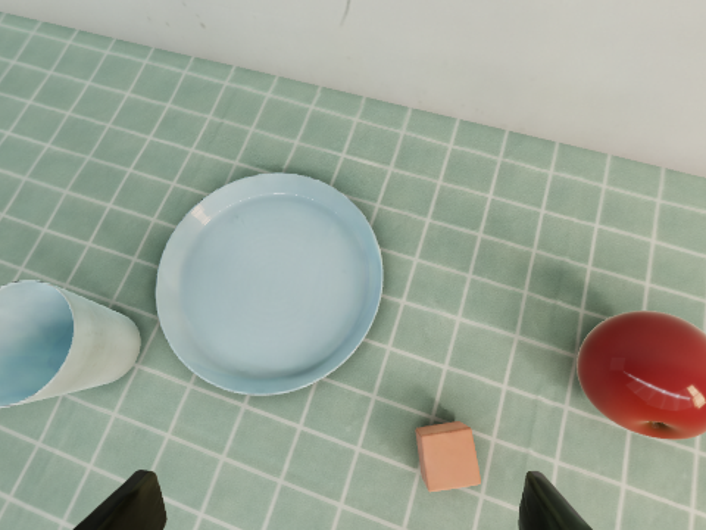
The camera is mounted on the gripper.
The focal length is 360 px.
1. Let me know the depth of the red apple seen at <692, 383>. Give it in millimeters.
200 mm
2. Report the depth value at the blue plate seen at <269, 327>. Give it in millimeters.
292 mm
3. Depth to the orange cube seen at <453, 455>, please. Give it in millimeters.
233 mm
